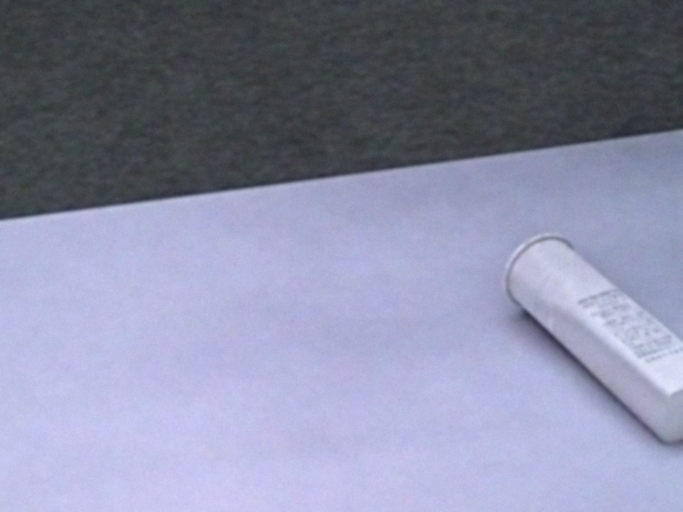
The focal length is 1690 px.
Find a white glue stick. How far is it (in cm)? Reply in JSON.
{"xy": [593, 315], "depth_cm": 51.7}
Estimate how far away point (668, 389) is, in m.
0.484
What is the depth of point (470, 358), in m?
0.543
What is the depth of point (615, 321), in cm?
51.3
